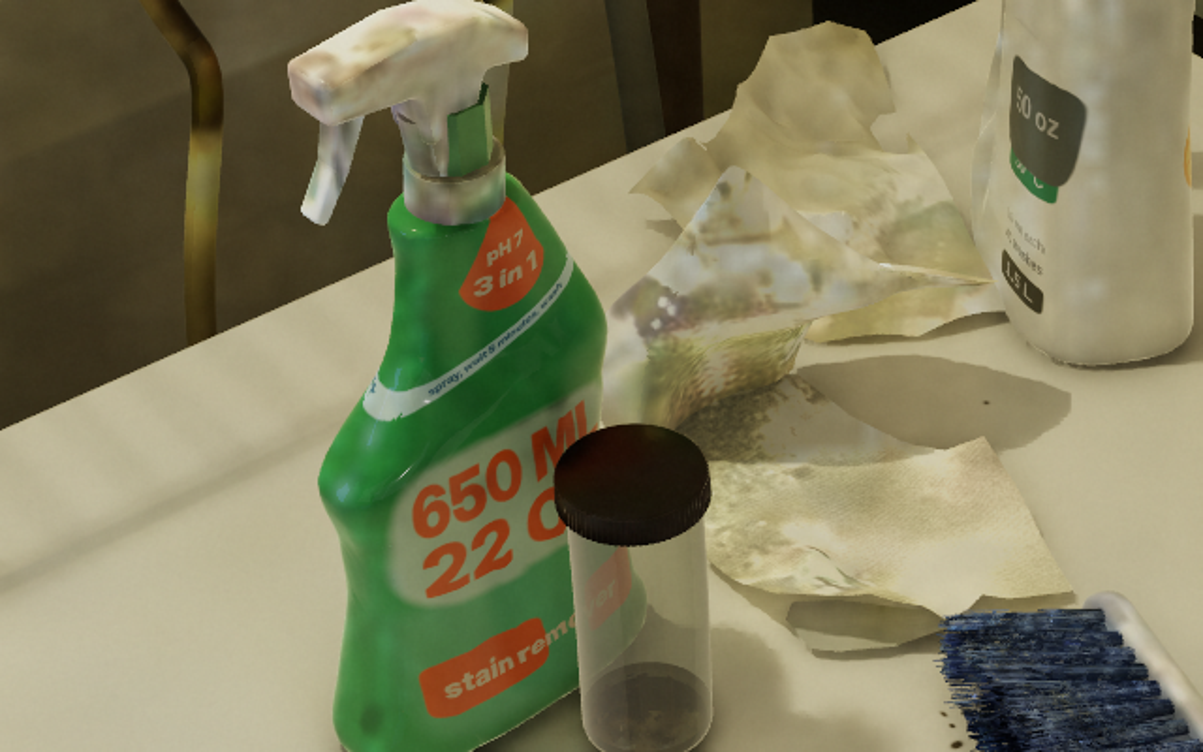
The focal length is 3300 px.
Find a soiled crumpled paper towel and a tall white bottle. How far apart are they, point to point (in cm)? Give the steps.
Soiled crumpled paper towel: at (927, 514), depth ~ 118.7 cm
Tall white bottle: at (1049, 166), depth ~ 122.8 cm
Offset in the image plane ~ 13.7 cm
Depth offset = 122.8 - 118.7 = 4.1 cm
Straight-line distance = sqrt(offset in the image plane**2 + depth offset**2) = sqrt(13.7**2 + 4.1**2) = 14.3 cm
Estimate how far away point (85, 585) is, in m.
1.19
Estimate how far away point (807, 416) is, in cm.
123.8
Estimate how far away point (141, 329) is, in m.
1.68
